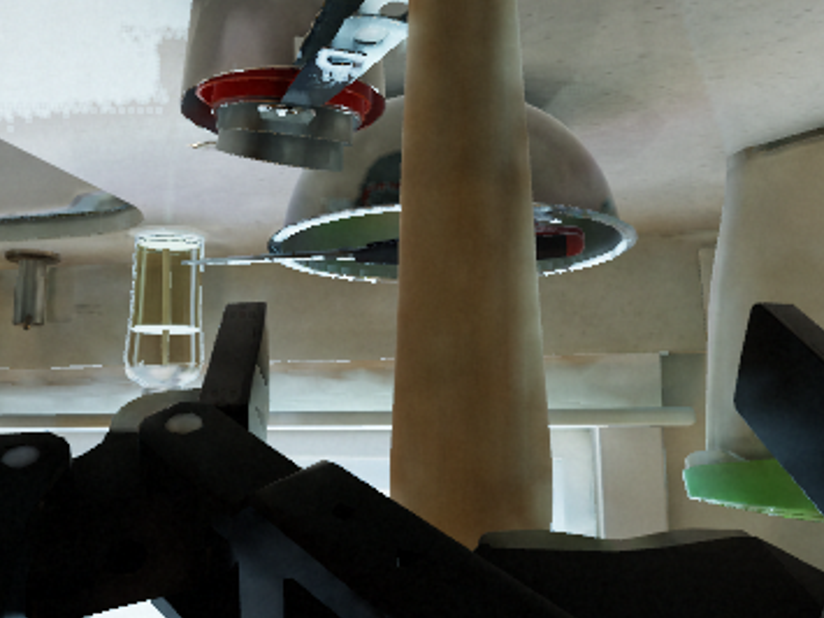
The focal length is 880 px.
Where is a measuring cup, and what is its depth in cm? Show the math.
Pixel: (240, 119)
Endpoints: (219, 111), (352, 128)
Size in the image = √((352 - 219)² + (128 - 111)²) = 134 px
Actual size ≈ 5.4 cm
Distance from the camera = focal length · actual size / size in the image = 880 · 5.4 / 134 = 35.5 cm
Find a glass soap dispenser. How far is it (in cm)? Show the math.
Pixel: (161, 317)
Endpoints: (130, 312), (201, 312)
Size in the image = 201 - 130 = 71 px
Actual size ≈ 6.0 cm
Distance from the camera = focal length · actual size / size in the image = 880 · 6.0 / 71 = 74.4 cm
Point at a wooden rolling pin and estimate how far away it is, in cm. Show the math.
Pixel: (456, 365)
Endpoints: (401, 147), (529, 147)
Size in the image = 529 - 401 = 128 px
Actual size ≈ 3.1 cm
Distance from the camera = focal length · actual size / size in the image = 880 · 3.1 / 128 = 21.3 cm
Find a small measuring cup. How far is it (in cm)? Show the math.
Pixel: (312, 156)
Endpoints: (216, 140), (343, 158)
Size in the image = √((343 - 216)² + (158 - 140)²) = 128 px
Actual size ≈ 5.1 cm
Distance from the camera = focal length · actual size / size in the image = 880 · 5.1 / 128 = 35.1 cm
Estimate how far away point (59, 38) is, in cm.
40.0
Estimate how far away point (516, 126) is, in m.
0.22
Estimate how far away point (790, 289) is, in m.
0.51
